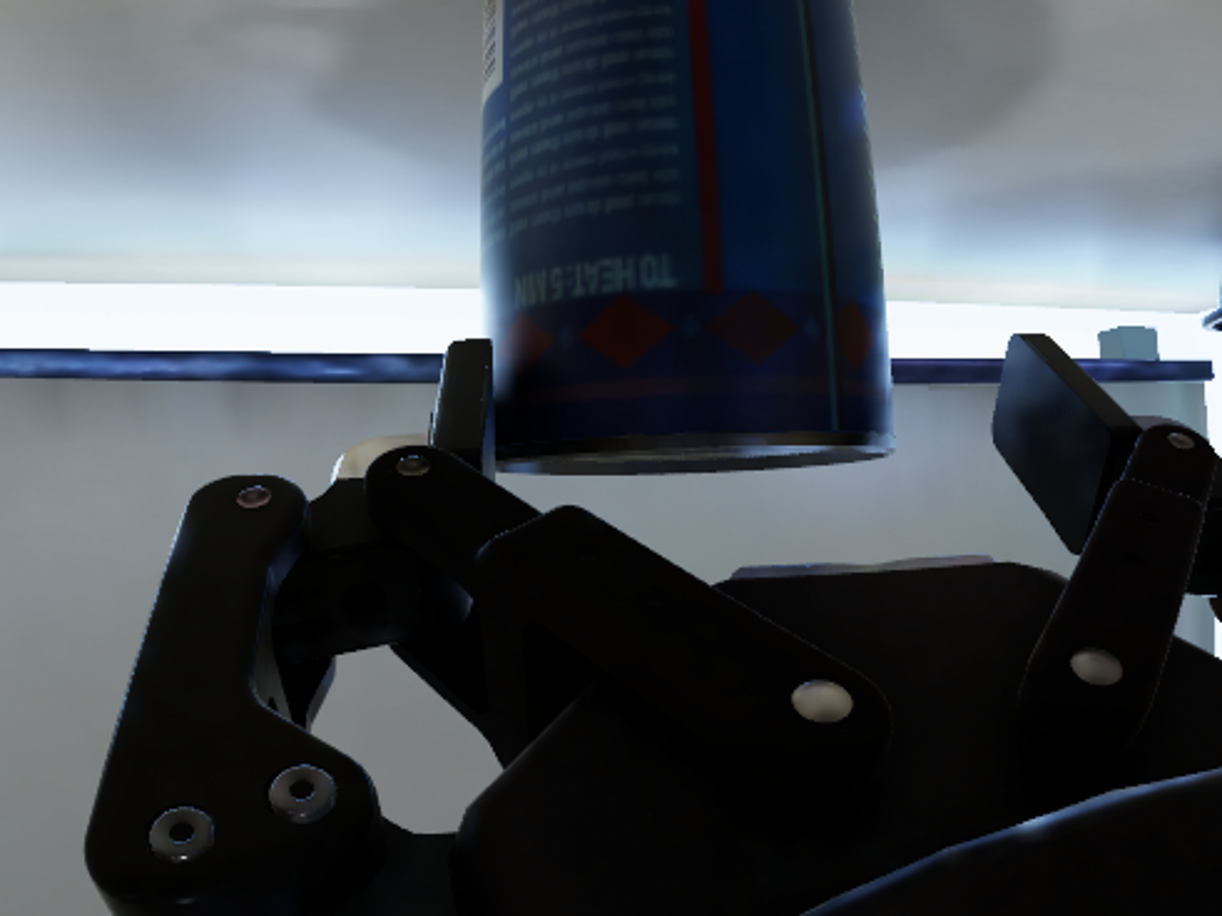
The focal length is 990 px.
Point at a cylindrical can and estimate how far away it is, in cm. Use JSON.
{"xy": [685, 292], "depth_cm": 14.2}
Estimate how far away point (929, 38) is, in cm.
25.1
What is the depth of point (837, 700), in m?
0.07
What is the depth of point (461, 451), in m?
0.12
